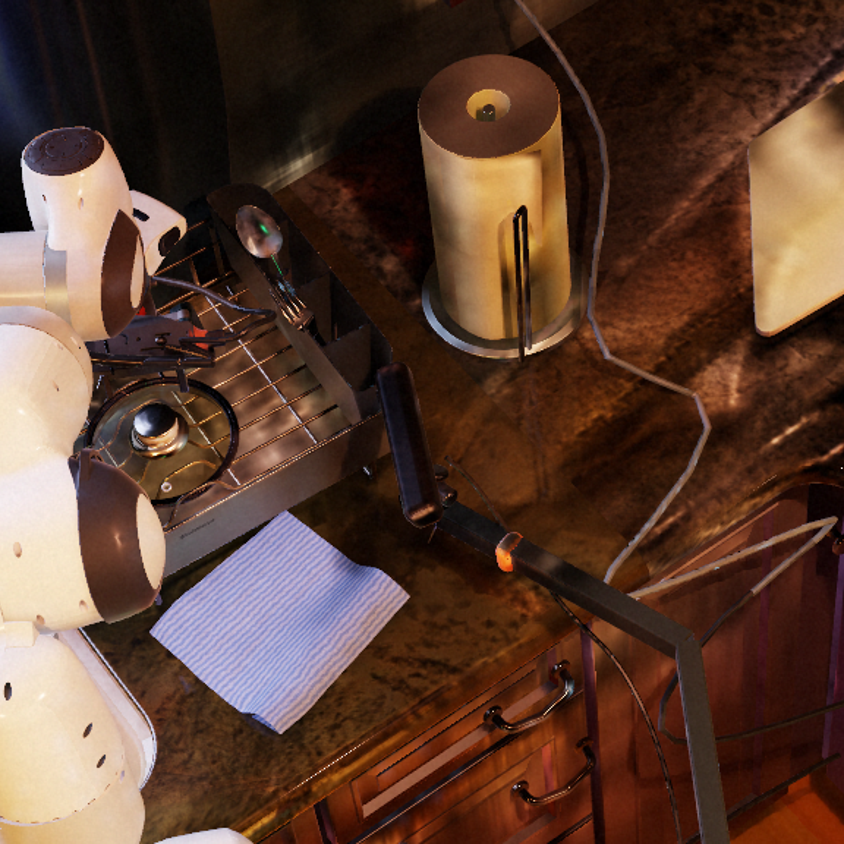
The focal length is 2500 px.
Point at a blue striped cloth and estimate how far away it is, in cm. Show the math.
Pixel: (249, 646)
Edges: (212, 688), (337, 549)
Size in the image = √((337 - 212)² + (688 - 549)²) = 187 px
True size ≈ 18.8 cm
Distance = focal length × true size / size in the image = 2500 × 18.8 / 187 = 251.3 cm
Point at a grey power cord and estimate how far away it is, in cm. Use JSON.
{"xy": [602, 220], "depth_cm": 252.5}
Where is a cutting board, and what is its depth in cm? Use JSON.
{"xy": [812, 192], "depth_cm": 261.6}
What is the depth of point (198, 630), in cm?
239.9
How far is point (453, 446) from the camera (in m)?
2.493
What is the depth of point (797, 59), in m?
2.743
